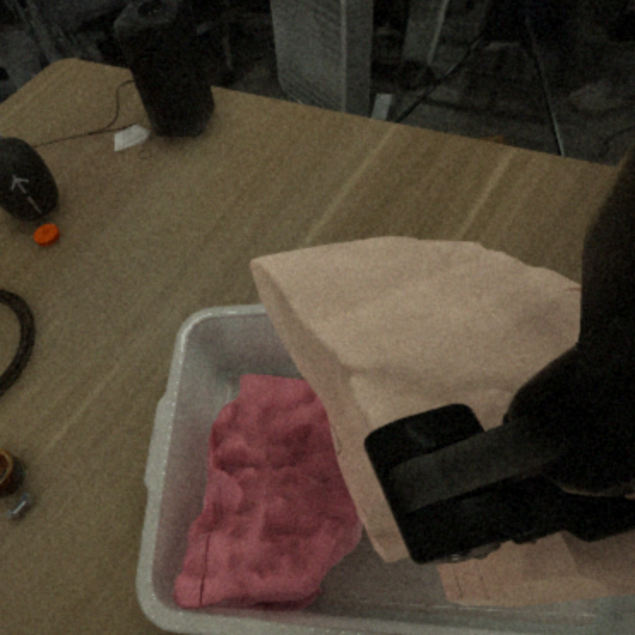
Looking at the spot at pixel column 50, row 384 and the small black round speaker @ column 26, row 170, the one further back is the small black round speaker @ column 26, row 170.
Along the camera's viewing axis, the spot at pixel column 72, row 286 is 22.2 inches out.
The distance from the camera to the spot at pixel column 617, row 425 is 2.9 inches.
